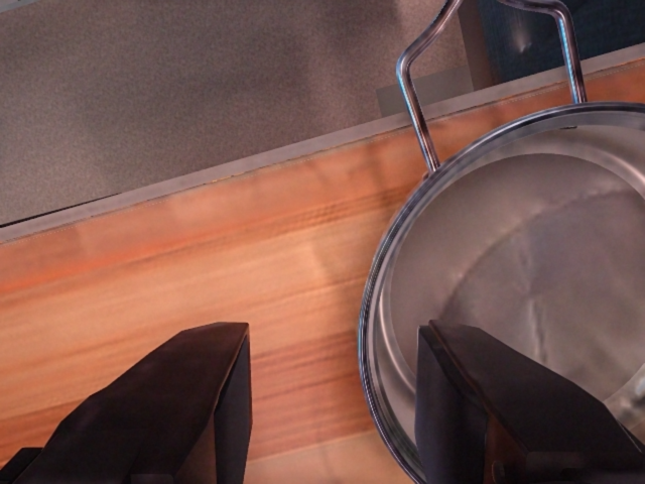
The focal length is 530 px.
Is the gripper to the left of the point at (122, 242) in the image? No
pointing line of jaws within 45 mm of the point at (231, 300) Yes
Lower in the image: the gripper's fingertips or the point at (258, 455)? The point at (258, 455)
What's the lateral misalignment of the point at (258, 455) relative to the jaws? Left by 20 mm
